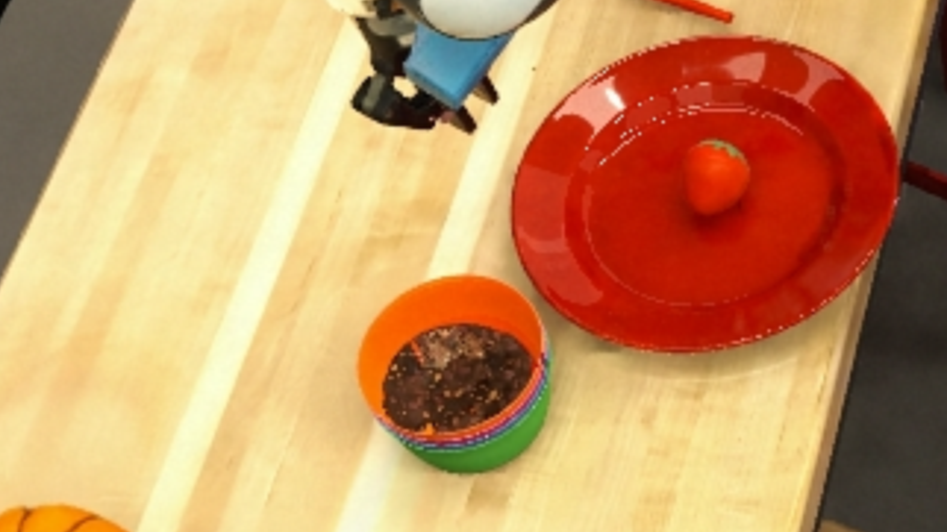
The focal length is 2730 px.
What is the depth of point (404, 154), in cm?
190.7
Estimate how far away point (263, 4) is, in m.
2.031
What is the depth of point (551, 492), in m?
1.703
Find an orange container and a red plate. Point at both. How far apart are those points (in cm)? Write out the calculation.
Orange container: at (424, 301), depth ≈ 175.0 cm
Red plate: at (739, 266), depth ≈ 177.7 cm
Offset in the image plane ≈ 20.5 cm
Depth offset = 177.7 − 175.0 = 2.7 cm
Straight-line distance = √(offset in the image plane² + depth offset²) = √(20.5² + 2.7²) = 20.7 cm
